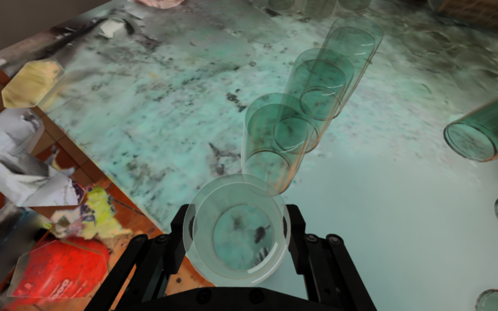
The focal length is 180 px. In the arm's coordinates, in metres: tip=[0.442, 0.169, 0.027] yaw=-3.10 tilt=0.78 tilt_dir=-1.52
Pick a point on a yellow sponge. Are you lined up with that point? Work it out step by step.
Yellow sponge: pixel (27, 87)
Spot straight below the gripper: (243, 231)
Gap right in the image ~ -0.322 m
Gap up in the image ~ 0.194 m
Image right, in the arm's axes = (cos(yaw), sin(yaw)) = (cos(-3.10), sin(-3.10)) = (-0.999, -0.042)
Image up, in the arm's axes = (-sin(yaw), cos(yaw)) = (0.042, -0.999)
Move = gap right * image right + gap up * image up = -0.322 * (-0.999, -0.042) + 0.194 * (0.042, -0.999) = (0.330, -0.180) m
Goal = tip + move = (0.442, 0.169) + (0.330, -0.180) = (0.772, -0.011) m
Distance to move = sqrt(0.330**2 + (-0.180)**2) = 0.376 m
Lined up (within 0.02 m)? 0.376 >= 0.02, so no
